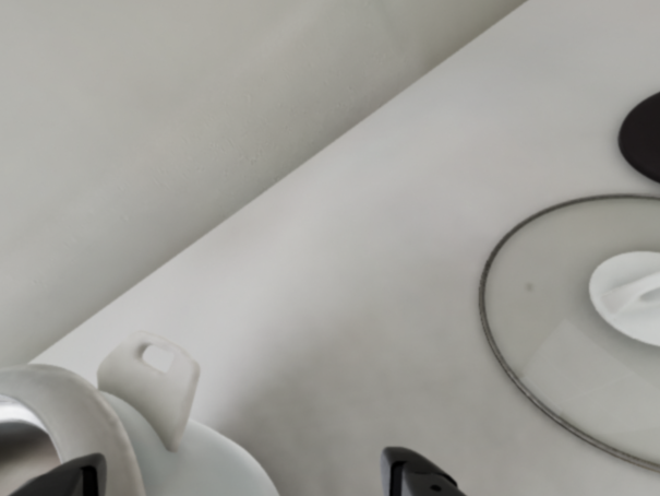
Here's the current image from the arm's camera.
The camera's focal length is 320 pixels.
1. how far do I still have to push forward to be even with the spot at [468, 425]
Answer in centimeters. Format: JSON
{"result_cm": 14.7}
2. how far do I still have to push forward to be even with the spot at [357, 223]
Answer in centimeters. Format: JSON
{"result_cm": 27.9}
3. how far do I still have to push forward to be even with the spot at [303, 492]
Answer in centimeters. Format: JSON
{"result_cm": 15.8}
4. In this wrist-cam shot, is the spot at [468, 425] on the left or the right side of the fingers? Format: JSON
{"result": "right"}
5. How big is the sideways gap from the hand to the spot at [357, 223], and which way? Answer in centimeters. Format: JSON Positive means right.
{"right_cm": 4.0}
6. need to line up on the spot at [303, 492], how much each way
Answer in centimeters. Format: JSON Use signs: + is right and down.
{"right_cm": -1.1, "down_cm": 13.9}
